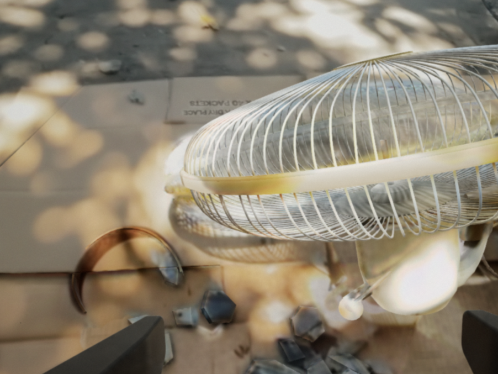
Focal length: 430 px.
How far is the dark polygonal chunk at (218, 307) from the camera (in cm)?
59.7
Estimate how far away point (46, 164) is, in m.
0.74
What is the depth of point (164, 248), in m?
0.63
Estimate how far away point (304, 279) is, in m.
0.61
